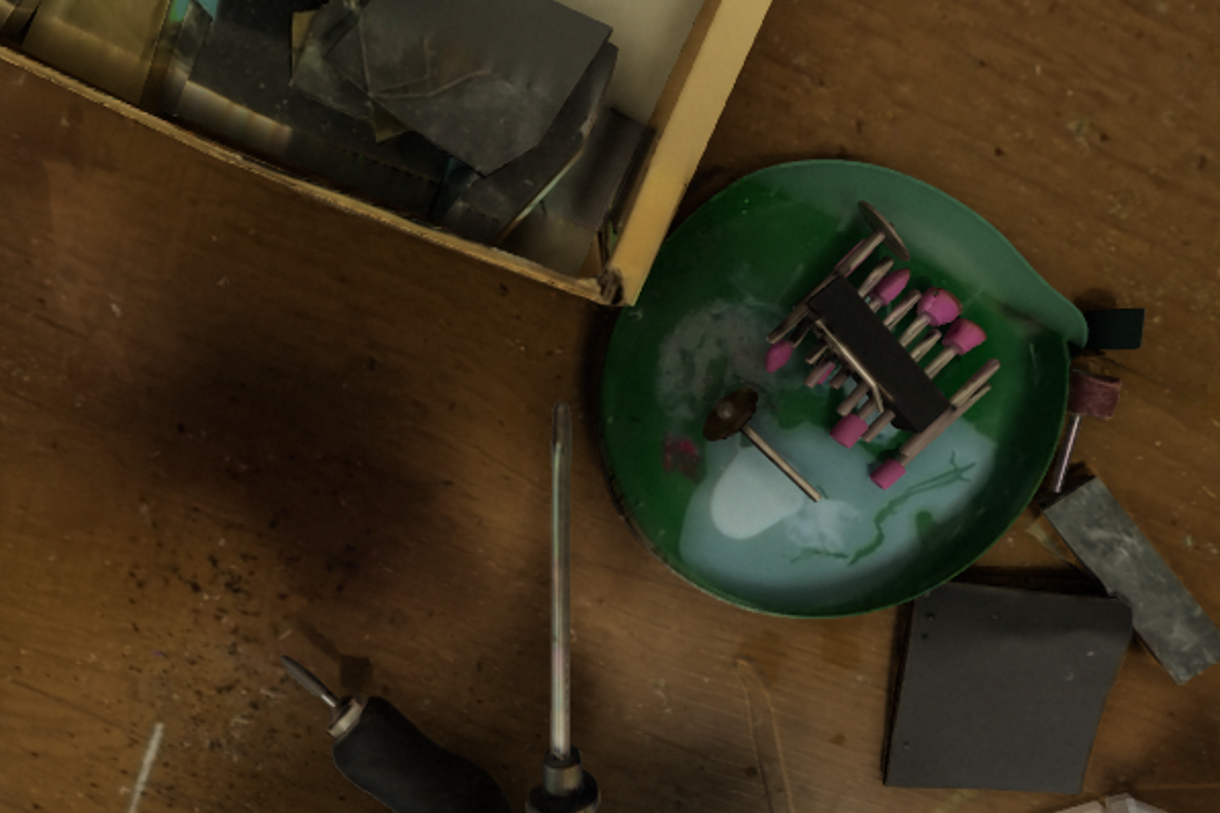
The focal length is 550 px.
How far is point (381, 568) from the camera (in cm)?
17.1
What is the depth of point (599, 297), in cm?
11.8
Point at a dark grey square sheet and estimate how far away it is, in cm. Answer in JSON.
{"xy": [1030, 701], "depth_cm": 16.9}
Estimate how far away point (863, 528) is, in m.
0.166
